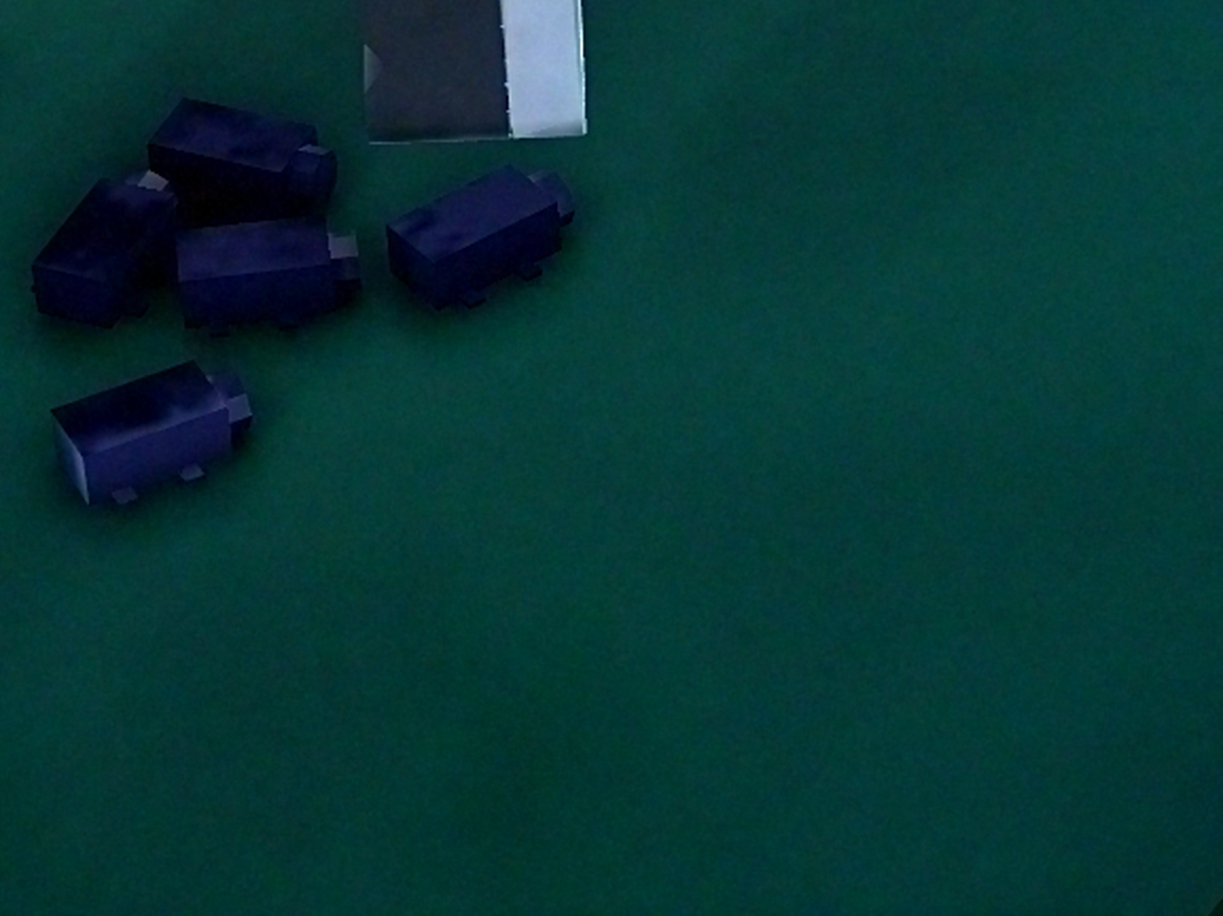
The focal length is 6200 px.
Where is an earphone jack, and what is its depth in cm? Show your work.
Location: (138, 454)
Endpoints: (63, 466), (247, 402)
Size in pixels = sqrt((247 - 63)^2 + (466 - 402)^2) = 195 px
True size ≈ 1.4 cm
Depth = focal length * true size / size in pixels = 6200 * 1.4 / 195 = 44.5 cm
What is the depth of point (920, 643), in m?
0.412
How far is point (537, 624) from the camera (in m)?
0.418
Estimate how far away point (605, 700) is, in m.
0.411
